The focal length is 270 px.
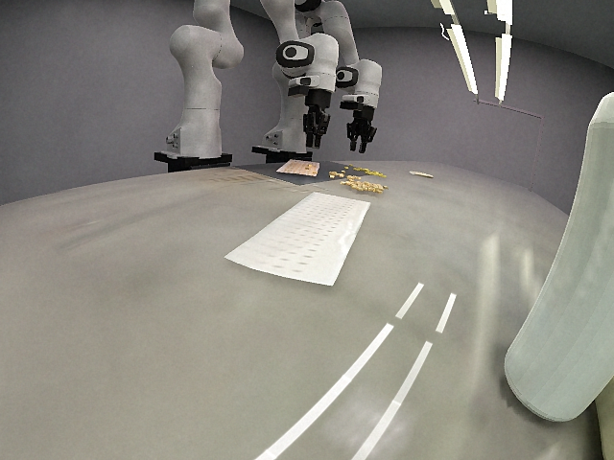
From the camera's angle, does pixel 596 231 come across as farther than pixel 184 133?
No

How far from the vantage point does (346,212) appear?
391 millimetres

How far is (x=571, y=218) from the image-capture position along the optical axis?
9.2cm

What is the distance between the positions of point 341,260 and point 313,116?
58.7 cm

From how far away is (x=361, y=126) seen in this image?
0.895 m

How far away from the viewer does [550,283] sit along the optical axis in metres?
0.101

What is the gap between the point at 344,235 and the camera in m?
0.304

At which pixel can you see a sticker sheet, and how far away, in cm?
[292,171], 68.7 cm

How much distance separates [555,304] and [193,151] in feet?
2.549

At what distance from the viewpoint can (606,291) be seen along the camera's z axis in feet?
0.202

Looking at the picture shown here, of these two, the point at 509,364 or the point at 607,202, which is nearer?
the point at 607,202

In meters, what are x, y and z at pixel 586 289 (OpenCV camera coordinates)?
(0.125, 0.027, 0.072)

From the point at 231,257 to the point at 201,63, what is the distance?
0.630m

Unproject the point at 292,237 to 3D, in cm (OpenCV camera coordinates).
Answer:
(-1.5, 0.7, 28.2)

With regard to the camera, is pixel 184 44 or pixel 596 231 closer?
pixel 596 231

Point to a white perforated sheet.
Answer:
[305, 229]

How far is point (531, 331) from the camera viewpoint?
0.104 meters

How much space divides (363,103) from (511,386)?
88.9 cm

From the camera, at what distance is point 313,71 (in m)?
0.662
